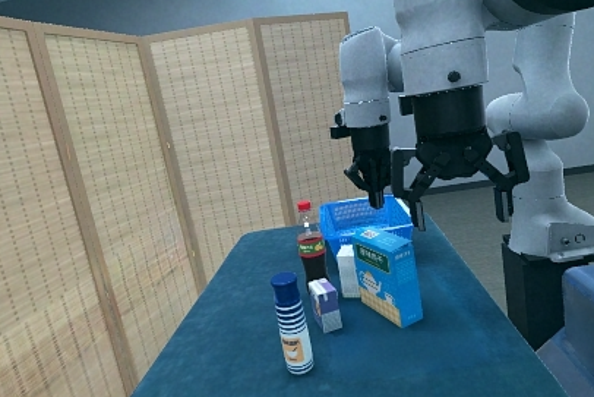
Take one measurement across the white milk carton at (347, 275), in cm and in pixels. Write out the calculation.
Actual size ≈ 11.9 cm
Edge pixels: (343, 246), (351, 297)
Apparent size = √((351 - 343)² + (297 - 246)²) = 52 px
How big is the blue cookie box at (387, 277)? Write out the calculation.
Actual size ≈ 18.8 cm
Edge pixels: (380, 230), (394, 323)
Apparent size = √((394 - 380)² + (323 - 230)²) = 94 px
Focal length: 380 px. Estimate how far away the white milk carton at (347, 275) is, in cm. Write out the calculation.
Depth = focal length × actual size / apparent size = 380 × 11.9 / 52 = 87.0 cm
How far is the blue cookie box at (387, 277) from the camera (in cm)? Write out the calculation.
Depth = focal length × actual size / apparent size = 380 × 18.8 / 94 = 76.0 cm
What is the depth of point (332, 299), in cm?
78.3
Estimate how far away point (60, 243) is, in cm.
128.3
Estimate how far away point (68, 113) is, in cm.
136.9
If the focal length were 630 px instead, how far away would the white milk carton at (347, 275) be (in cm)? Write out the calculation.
Depth = focal length × actual size / apparent size = 630 × 11.9 / 52 = 144.2 cm
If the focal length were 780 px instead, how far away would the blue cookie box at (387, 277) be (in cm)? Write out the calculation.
Depth = focal length × actual size / apparent size = 780 × 18.8 / 94 = 156.0 cm
